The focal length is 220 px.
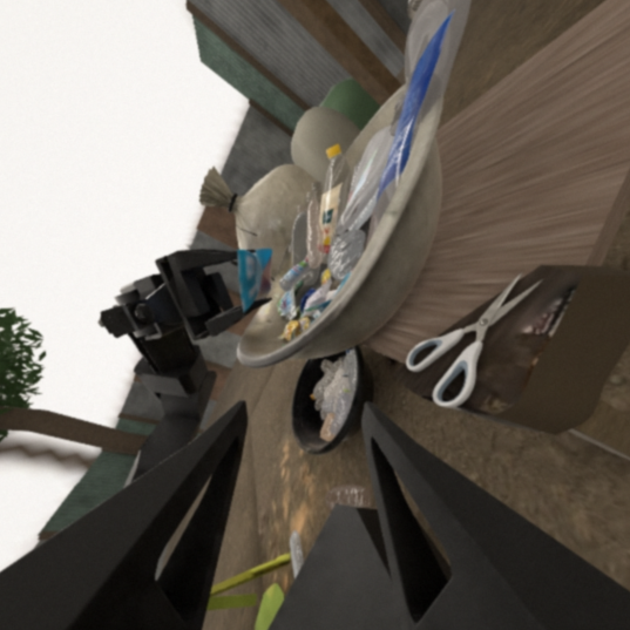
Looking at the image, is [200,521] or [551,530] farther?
[551,530]

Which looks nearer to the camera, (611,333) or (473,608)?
(473,608)

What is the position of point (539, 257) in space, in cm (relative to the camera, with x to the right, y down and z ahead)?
(19.8, -4.9, 20.7)

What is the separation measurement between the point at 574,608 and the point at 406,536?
0.053 m

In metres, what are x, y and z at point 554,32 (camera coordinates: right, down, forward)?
(0.971, -1.143, 1.013)

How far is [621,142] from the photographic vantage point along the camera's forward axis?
7.70 inches

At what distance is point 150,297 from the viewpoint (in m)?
0.228

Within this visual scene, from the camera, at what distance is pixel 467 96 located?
1362mm

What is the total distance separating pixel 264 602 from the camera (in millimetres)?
869

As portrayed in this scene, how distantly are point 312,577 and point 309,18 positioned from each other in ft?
6.680

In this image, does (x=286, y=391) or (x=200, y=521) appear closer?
(x=200, y=521)

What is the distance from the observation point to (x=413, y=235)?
238 millimetres

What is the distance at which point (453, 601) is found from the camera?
43 mm

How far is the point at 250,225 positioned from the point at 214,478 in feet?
2.621

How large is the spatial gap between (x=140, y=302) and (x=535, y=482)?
793mm

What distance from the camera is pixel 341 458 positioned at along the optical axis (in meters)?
0.967

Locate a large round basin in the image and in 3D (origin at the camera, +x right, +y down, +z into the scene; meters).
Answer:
[418,214], at (0.102, -0.099, 0.233)

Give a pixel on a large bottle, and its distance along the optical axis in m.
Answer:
[446,2], 0.218 m

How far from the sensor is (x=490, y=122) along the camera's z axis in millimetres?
337
